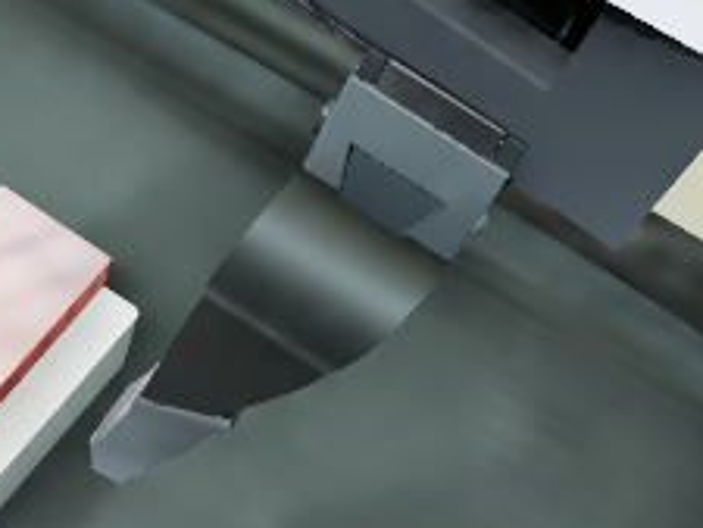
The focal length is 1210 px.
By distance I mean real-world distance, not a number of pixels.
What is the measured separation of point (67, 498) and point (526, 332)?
112 millimetres

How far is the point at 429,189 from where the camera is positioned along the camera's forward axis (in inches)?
5.00

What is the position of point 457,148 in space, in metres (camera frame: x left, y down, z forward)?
(-0.011, -0.012, 0.123)

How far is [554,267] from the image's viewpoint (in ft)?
0.95

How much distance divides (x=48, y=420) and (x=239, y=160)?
89 mm

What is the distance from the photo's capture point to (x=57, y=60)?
28.0 cm

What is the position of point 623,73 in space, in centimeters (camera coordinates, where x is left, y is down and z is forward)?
(-2.5, -1.8, 11.5)

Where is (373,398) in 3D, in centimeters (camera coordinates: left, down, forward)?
(-0.5, 2.9, 25.9)

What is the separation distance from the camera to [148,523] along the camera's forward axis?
231 mm

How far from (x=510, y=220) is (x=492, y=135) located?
172 millimetres

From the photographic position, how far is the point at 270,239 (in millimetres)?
128

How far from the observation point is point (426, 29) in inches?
4.75

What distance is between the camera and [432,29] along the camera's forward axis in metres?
0.12

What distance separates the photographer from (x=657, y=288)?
0.30 m

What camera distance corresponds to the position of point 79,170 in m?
0.27
